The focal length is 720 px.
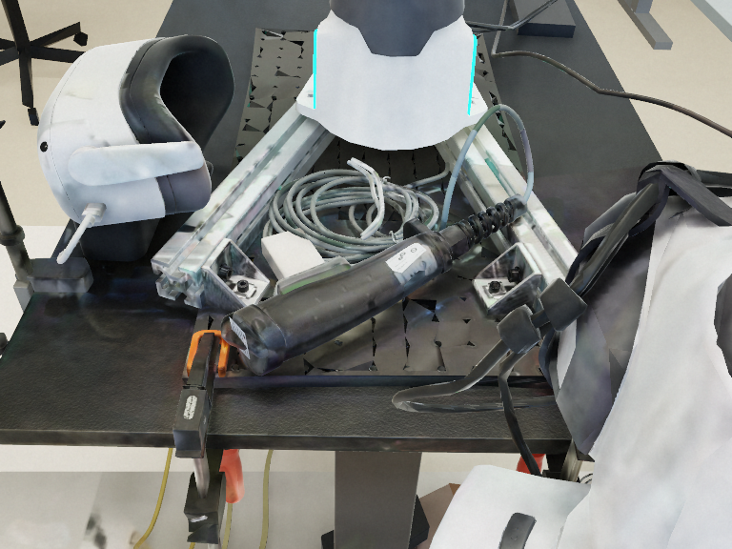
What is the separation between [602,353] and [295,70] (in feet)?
2.342

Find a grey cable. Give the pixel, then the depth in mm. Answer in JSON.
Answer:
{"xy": [477, 126], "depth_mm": 561}

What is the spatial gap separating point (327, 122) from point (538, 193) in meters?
0.224

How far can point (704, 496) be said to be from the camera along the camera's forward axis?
17.4 cm

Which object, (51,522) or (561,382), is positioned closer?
(561,382)

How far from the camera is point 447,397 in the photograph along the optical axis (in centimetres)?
53.2

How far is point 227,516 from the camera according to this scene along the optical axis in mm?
1302

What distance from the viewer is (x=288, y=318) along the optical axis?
50.5cm

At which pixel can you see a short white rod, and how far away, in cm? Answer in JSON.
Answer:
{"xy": [71, 245], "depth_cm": 51.5}

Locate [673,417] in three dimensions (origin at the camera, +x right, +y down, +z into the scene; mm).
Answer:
(77, 36, 182)

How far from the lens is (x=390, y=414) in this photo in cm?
51.9

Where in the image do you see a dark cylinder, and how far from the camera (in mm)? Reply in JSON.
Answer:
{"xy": [308, 294], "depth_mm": 518}

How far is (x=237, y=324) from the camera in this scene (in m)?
0.511

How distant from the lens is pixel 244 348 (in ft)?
1.667

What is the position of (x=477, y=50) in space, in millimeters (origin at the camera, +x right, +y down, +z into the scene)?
(144, -288, 930)

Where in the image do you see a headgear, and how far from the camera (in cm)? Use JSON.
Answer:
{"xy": [137, 148], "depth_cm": 50.4}

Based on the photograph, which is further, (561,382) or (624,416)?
(561,382)

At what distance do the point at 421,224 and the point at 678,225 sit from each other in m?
0.334

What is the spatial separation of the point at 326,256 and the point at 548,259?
0.187 m

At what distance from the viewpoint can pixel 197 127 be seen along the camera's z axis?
66.8cm

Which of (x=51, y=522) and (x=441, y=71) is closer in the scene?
(x=441, y=71)
